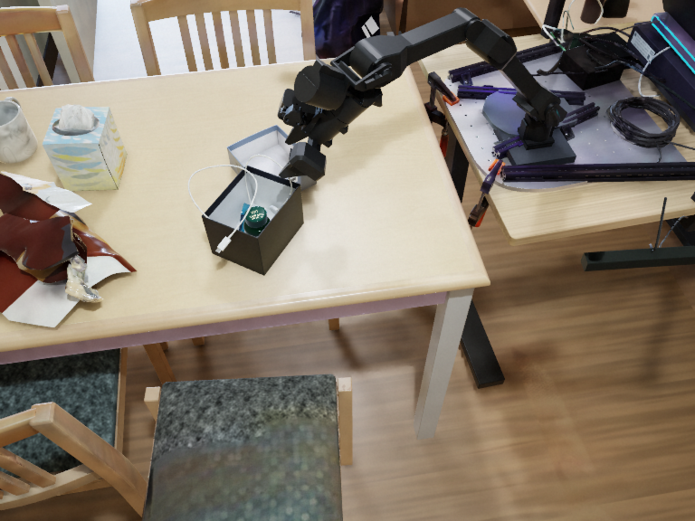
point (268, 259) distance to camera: 4 ft
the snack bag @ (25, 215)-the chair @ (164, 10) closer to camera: the snack bag
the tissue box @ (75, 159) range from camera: 4 ft
